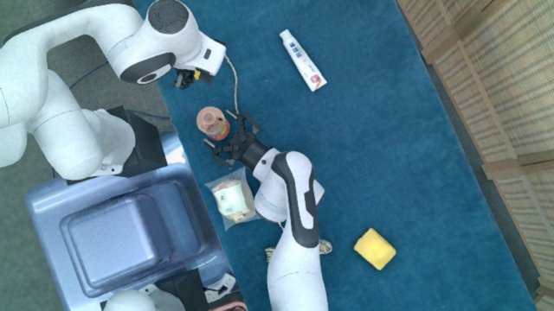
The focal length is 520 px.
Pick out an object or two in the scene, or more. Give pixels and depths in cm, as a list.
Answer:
- plastic drink bottle [210, 122]: 125.0 cm
- yellow block [368, 247]: 139.5 cm
- white toothpaste tube [299, 56]: 144.3 cm

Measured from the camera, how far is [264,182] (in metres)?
1.20

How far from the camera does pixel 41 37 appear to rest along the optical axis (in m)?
0.87

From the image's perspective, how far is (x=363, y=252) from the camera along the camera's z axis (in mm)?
1394

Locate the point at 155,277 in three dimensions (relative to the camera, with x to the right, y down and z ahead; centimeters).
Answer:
(-41.0, 41.2, 176.6)

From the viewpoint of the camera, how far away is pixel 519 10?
141.3cm

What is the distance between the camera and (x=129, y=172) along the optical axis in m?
1.66

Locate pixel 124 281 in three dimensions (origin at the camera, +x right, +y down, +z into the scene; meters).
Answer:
(-0.427, 0.352, 1.467)

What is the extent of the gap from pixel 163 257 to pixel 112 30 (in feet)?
2.38

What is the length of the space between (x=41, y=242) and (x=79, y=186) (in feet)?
0.77

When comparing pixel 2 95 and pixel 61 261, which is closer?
pixel 2 95

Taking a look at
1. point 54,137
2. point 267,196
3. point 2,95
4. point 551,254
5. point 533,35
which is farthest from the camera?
point 551,254

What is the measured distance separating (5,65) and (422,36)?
66.94 inches

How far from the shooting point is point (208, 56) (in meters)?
1.06

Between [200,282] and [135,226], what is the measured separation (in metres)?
0.42

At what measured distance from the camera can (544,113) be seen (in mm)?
1514

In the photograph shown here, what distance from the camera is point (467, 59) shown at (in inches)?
72.68

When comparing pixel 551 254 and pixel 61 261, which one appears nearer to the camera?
pixel 61 261
